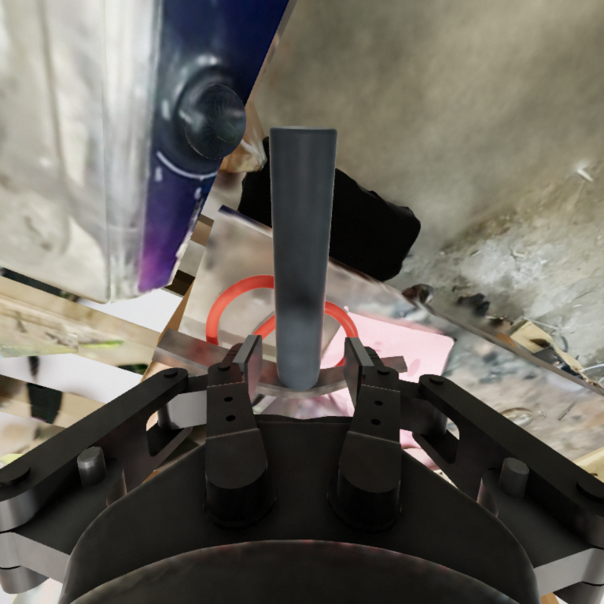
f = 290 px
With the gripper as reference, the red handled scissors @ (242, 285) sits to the left.
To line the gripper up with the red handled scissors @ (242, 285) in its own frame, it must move 3 cm up.
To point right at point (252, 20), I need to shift 2 cm to the left and 16 cm up.
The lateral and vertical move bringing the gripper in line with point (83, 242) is 13 cm to the left and 6 cm up.
